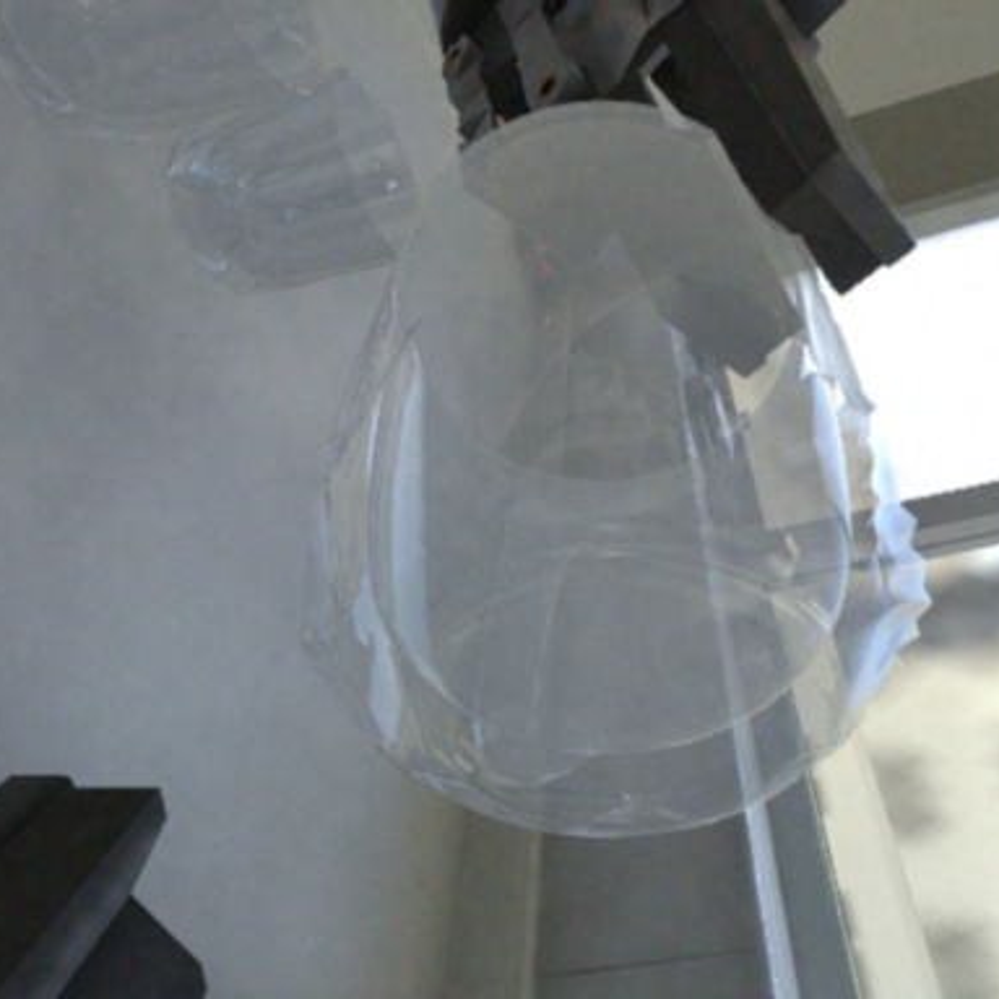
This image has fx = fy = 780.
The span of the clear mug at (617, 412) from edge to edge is 6.6 centimeters.
